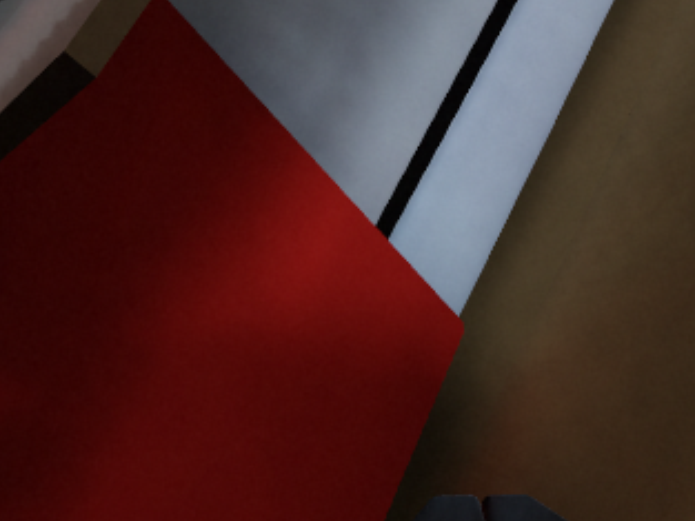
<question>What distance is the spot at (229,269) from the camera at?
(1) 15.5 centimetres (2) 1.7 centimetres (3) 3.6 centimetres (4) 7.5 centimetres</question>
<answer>(1)</answer>
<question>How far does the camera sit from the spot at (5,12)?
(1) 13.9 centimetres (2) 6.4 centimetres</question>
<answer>(1)</answer>
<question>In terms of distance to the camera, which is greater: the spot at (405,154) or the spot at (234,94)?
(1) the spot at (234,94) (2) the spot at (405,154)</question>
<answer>(2)</answer>
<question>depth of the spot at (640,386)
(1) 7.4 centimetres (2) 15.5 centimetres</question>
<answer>(2)</answer>
